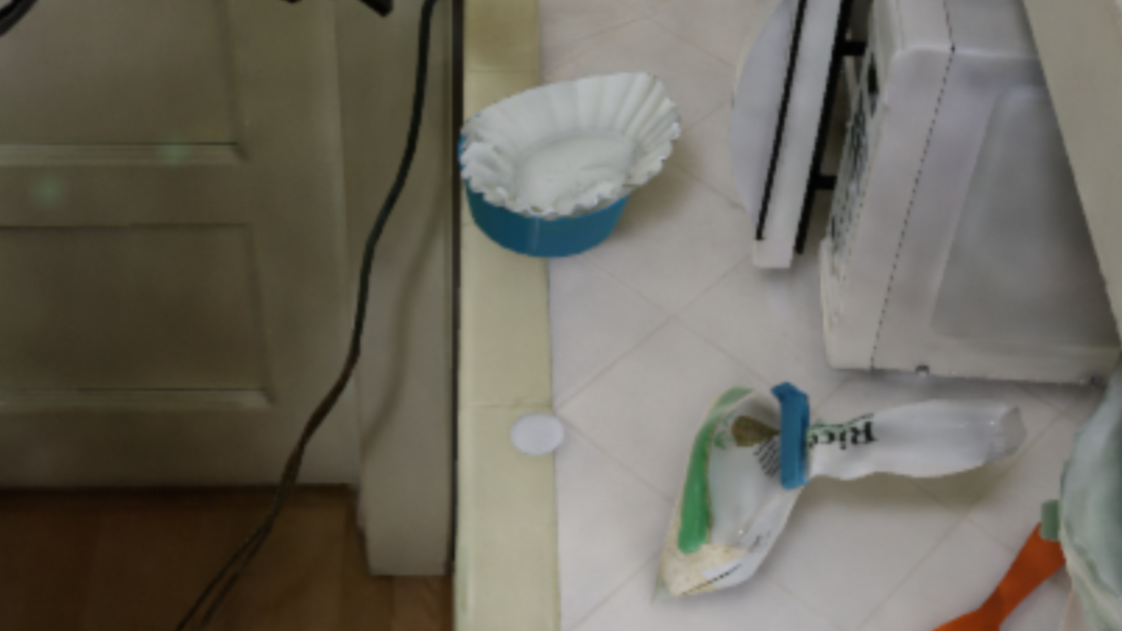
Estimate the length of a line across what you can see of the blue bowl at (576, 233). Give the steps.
Physical size ~ 9.0 cm
Opposite edges: (472, 215), (613, 227)
Apparent size = sqrt((613 - 472)**2 + (227 - 215)**2) = 142 px
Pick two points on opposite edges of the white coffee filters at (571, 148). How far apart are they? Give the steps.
Physical size ~ 13.3 cm
Opposite edges: (466, 166), (677, 131)
Apparent size = sqrt((677 - 466)**2 + (166 - 131)**2) = 214 px
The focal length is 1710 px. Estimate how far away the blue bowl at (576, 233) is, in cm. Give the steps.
Depth = focal length * physical size / apparent size = 1710 * 9.0 / 142 = 108.4 cm
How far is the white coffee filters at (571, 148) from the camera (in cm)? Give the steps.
Depth = focal length * physical size / apparent size = 1710 * 13.3 / 214 = 106.3 cm
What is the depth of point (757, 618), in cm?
91.5
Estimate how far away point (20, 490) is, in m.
2.046
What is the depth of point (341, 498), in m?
2.062
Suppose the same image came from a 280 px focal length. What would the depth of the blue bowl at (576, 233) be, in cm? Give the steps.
Depth = focal length * physical size / apparent size = 280 * 9.0 / 142 = 17.7 cm
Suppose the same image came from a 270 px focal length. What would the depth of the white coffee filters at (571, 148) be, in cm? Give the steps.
Depth = focal length * physical size / apparent size = 270 * 13.3 / 214 = 16.8 cm
